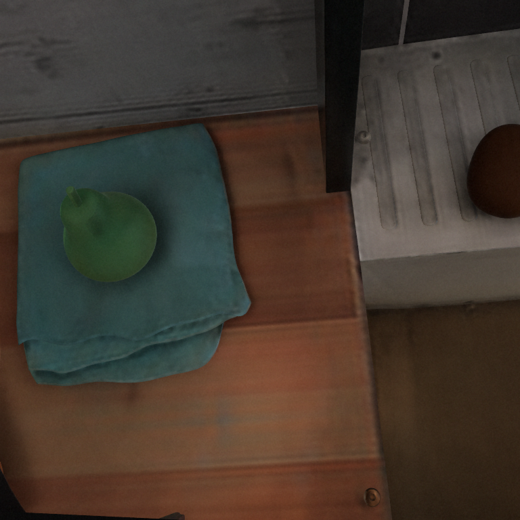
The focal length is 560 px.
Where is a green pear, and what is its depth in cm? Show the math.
Location: (95, 228)
Edges: (63, 231), (156, 242)
Apparent span = sqrt((156 - 63)^2 + (242 - 231)^2) = 94 px
True span: about 3.9 cm
Depth = focal length * true span / apparent span = 560 * 3.9 / 94 = 23.2 cm
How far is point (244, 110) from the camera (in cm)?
28.8
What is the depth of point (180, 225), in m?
0.26
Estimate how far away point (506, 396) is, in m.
0.33
